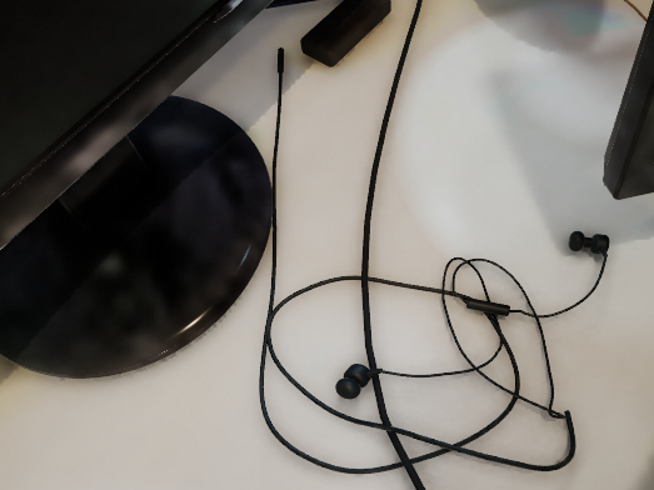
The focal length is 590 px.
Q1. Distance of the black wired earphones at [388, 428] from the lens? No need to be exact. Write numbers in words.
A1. thirty-one centimetres

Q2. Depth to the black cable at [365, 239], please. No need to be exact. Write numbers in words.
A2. thirty-seven centimetres

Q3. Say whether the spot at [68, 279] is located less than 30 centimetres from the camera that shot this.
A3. no

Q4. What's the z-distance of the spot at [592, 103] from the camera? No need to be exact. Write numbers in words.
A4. forty-two centimetres

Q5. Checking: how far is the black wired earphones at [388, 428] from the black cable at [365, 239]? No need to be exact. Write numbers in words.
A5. twelve centimetres

